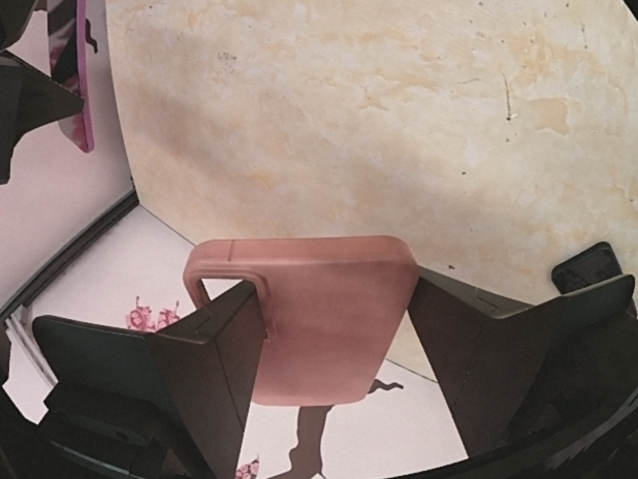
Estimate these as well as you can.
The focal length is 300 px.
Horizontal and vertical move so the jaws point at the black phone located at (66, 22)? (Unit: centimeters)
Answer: left by 17.9 centimeters, up by 14.7 centimeters
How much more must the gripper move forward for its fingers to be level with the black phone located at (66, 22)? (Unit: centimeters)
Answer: about 7.0 centimeters
